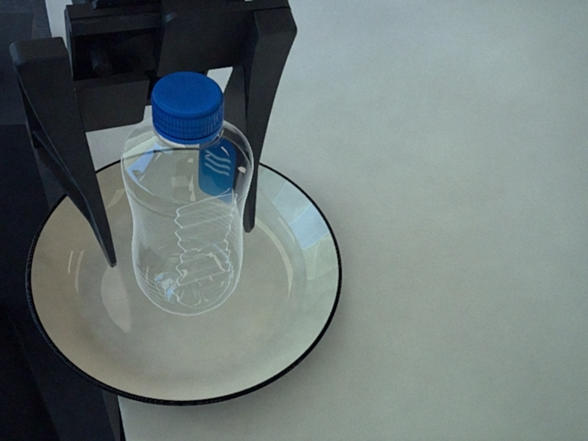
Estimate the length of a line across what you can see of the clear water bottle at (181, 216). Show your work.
True size ≈ 5.5 cm
Edge pixels: (132, 214), (242, 219)
Size in the image = sqrt((242 - 132)^2 + (219 - 214)^2) = 110 px
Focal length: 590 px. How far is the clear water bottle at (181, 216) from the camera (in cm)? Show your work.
Depth = focal length * true size / size in the image = 590 * 5.5 / 110 = 29.5 cm
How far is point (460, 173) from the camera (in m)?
0.48
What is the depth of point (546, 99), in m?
0.56
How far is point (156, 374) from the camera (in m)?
0.33
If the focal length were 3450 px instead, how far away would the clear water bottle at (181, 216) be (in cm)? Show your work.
Depth = focal length * true size / size in the image = 3450 * 5.5 / 110 = 172.5 cm
